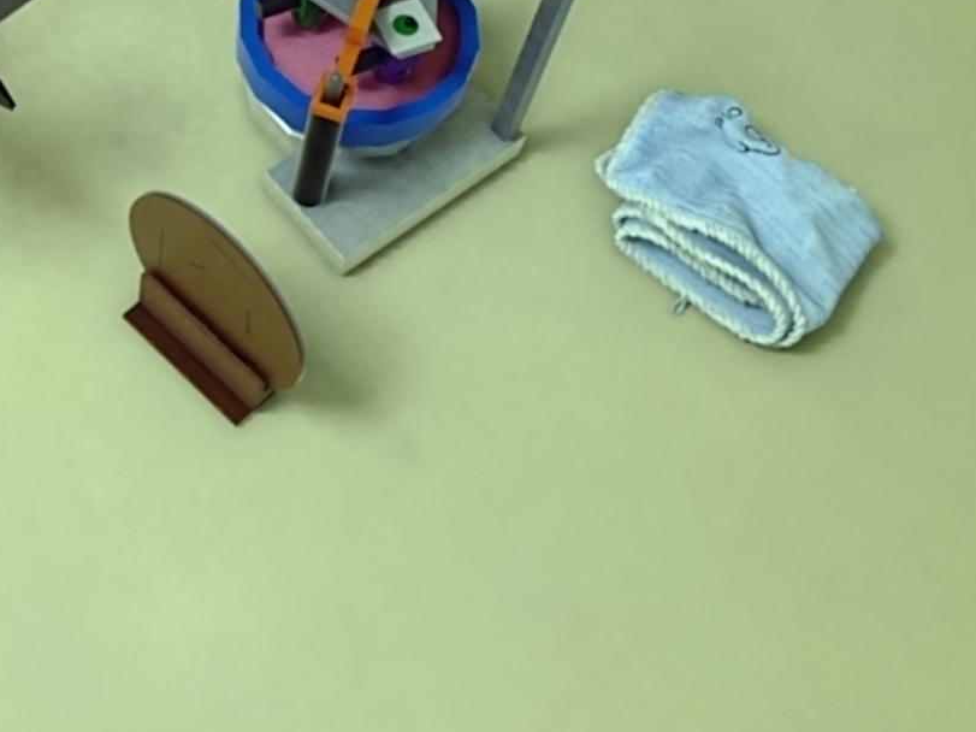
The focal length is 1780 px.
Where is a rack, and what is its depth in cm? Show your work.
Location: (240, 396)
Edge pixels: (138, 299), (256, 409)
Apparent span = √((256 − 138)² + (409 − 299)²) = 161 px
True span ≈ 10.6 cm
Distance from the camera = focal length × true span / apparent span = 1780 × 10.6 / 161 = 117.2 cm
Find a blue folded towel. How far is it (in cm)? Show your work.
Location: (723, 189)
Edge pixels: (618, 144), (835, 304)
Apparent span = √((835 − 618)² + (304 − 144)²) = 270 px
True span ≈ 17.5 cm
Distance from the camera = focal length × true span / apparent span = 1780 × 17.5 / 270 = 115.4 cm
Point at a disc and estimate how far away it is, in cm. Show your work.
Location: (155, 229)
Edge pixels: (135, 199), (305, 367)
Apparent span = √((305 − 135)² + (367 − 199)²) = 239 px
True span ≈ 14.4 cm
Distance from the camera = focal length × true span / apparent span = 1780 × 14.4 / 239 = 107.2 cm
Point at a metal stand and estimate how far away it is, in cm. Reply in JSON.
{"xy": [390, 195], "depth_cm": 117.7}
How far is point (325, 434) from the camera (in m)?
1.114
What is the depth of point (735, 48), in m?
1.297
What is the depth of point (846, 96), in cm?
128.6
